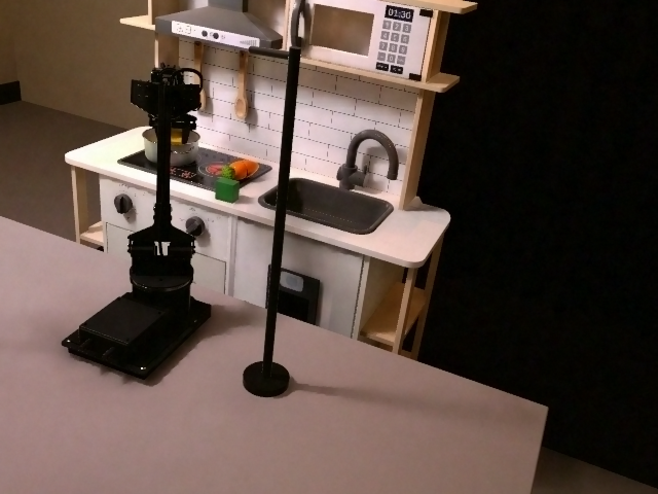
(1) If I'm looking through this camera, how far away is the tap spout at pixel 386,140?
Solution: The depth is 1.29 metres.
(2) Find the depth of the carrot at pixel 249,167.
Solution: Roughly 1.35 metres from the viewpoint.
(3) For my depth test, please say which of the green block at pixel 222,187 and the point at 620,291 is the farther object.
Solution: It would be the point at 620,291.
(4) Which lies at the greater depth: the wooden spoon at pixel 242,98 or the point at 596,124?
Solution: the point at 596,124
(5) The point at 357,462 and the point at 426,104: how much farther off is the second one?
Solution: Around 0.39 metres, I think.
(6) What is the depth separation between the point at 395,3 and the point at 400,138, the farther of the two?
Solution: Just about 0.19 metres.
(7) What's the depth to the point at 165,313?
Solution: Roughly 1.01 metres.
